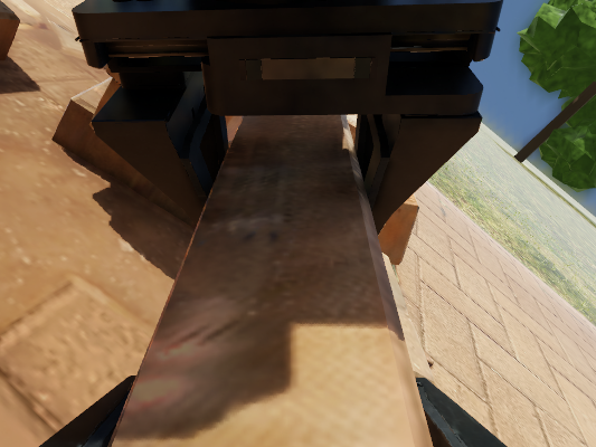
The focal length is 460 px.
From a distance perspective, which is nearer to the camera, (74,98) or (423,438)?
(423,438)

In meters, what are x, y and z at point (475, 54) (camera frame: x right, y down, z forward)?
(0.042, -0.040, 0.110)

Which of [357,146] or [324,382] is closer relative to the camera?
[324,382]

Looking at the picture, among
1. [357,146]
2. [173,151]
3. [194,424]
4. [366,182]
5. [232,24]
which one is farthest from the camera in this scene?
[357,146]

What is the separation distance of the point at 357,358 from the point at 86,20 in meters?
0.097

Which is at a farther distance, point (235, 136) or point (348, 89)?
point (235, 136)

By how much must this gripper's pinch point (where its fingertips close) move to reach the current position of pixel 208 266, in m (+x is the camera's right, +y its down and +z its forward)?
(-0.017, -0.027, 0.011)

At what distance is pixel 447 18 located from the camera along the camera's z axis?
0.344 feet

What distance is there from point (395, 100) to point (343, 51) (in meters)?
0.018

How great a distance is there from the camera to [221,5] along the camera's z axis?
0.352ft

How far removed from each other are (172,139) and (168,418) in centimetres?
7.8

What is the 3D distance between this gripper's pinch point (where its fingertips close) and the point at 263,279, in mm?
26

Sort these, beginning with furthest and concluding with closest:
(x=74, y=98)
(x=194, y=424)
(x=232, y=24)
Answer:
(x=74, y=98) → (x=232, y=24) → (x=194, y=424)

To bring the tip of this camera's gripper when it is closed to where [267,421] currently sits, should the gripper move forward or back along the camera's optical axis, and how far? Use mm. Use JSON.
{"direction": "back", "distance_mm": 24}

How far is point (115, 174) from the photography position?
16.34 inches

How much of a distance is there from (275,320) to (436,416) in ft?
0.109

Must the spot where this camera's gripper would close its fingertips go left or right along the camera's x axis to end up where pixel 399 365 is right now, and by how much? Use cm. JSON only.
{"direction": "right", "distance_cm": 2.3}

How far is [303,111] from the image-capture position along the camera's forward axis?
0.117m

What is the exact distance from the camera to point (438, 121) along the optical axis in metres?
0.119

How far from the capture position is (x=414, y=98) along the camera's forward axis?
0.377 ft

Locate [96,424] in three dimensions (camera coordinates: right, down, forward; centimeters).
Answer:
(-3.2, 3.2, 7.2)

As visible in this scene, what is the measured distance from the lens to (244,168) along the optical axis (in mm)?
156

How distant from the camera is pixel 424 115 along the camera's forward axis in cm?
11.8

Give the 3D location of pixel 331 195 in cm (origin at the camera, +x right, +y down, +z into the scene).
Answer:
(1.0, -0.9, 14.0)

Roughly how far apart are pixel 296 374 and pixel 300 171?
0.088m

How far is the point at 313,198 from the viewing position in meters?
0.138

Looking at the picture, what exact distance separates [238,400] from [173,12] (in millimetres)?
85
